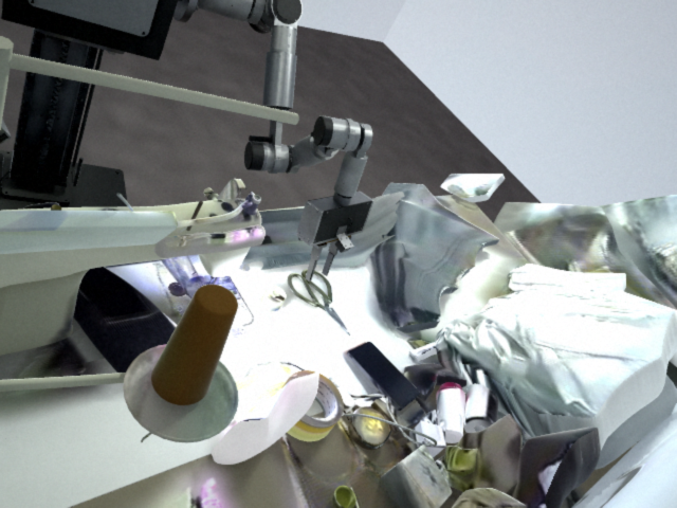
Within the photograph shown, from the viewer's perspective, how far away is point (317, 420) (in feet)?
3.282

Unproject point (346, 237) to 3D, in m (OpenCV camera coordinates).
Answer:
(0.016, -0.033, 1.212)

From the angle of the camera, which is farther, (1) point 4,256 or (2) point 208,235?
(2) point 208,235

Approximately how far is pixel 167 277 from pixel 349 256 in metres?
0.457

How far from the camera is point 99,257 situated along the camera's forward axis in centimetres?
86.2

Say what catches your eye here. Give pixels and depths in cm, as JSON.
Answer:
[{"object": "white cylinder", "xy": [454, 410], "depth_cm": 116.2}, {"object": "brown thread cone", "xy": [199, 336], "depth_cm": 53.9}, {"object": "dark bag", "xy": [569, 453], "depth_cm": 94.1}]

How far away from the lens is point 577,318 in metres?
1.279

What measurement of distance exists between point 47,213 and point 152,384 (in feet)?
0.877

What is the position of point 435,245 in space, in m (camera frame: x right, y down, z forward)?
(0.243, -0.023, 1.519)

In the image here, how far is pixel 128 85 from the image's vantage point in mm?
365

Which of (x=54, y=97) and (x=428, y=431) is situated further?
(x=54, y=97)

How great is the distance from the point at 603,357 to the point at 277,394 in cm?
67.6

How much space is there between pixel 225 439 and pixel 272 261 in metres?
0.470

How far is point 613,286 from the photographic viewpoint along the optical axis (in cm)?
155.8

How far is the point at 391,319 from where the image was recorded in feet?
4.360

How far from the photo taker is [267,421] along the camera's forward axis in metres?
0.839

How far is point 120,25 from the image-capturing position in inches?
45.98

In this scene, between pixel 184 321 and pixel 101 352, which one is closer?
pixel 184 321
